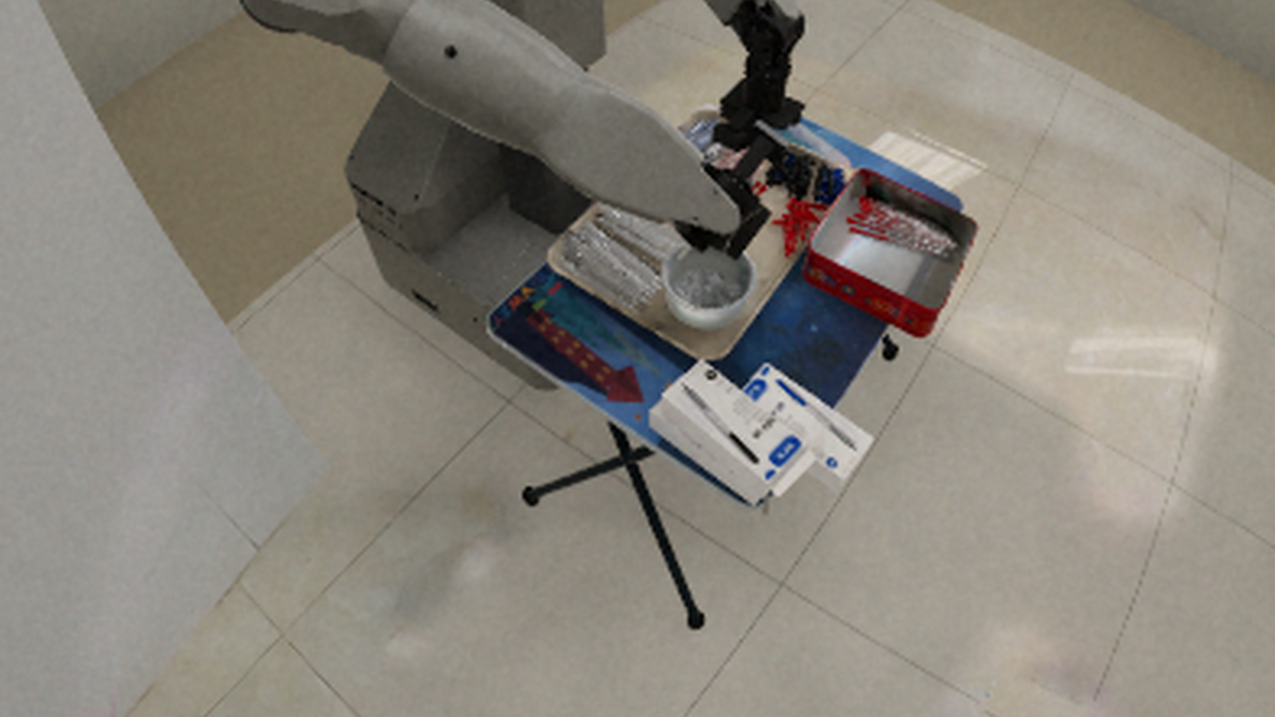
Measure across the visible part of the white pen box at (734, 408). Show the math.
True span ≈ 16.5 cm
Edges: (694, 367), (800, 476)
Apparent span = sqrt((800 - 694)^2 + (476 - 367)^2) = 152 px
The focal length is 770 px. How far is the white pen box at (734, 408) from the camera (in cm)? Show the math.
Distance = focal length * true span / apparent span = 770 * 16.5 / 152 = 83.6 cm
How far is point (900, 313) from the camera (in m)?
0.928
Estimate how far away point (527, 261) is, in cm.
130.8
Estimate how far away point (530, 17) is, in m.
0.963
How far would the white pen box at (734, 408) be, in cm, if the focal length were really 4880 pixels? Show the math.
Distance = focal length * true span / apparent span = 4880 * 16.5 / 152 = 529.7 cm
